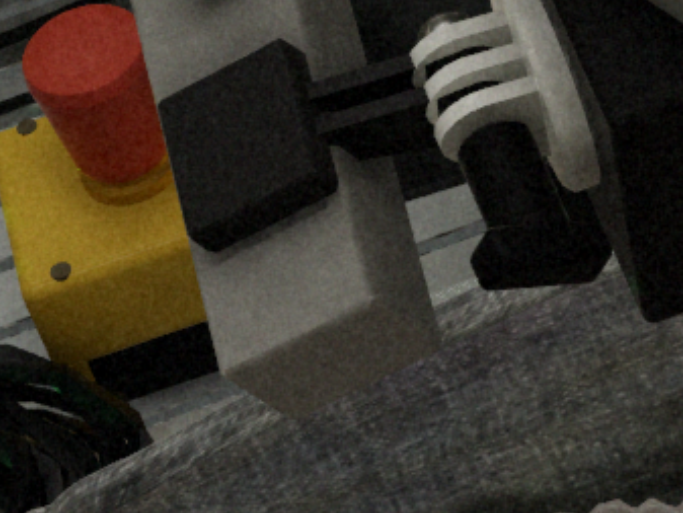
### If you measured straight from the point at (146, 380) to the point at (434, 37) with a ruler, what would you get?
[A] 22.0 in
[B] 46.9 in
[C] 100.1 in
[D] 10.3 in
[A] 22.0 in

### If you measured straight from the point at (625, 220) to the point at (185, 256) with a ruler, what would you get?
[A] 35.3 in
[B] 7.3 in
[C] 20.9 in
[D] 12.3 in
[C] 20.9 in

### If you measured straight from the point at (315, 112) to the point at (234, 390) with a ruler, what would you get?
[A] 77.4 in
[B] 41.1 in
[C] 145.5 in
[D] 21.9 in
[D] 21.9 in

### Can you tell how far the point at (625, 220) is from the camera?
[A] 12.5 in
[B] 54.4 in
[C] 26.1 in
[C] 26.1 in

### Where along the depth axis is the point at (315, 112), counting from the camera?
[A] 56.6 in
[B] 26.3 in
[B] 26.3 in

